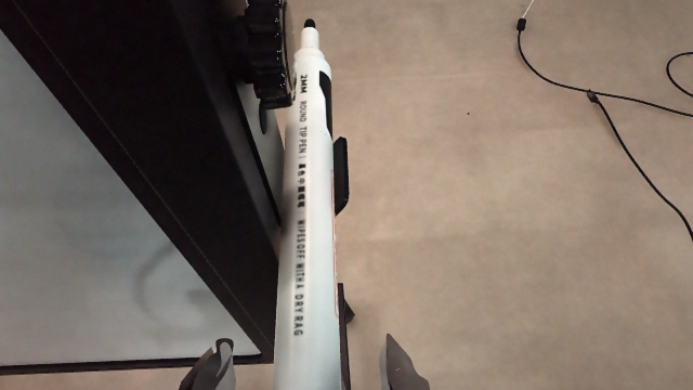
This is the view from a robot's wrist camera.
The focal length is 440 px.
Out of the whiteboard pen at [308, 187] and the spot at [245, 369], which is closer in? whiteboard pen at [308, 187]
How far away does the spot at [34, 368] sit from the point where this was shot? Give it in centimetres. 27.0
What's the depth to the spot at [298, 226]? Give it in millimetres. 112
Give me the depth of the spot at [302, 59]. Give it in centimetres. 14.4
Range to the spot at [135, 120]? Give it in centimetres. 7.4
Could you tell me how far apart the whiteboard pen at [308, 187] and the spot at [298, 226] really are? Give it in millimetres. 12
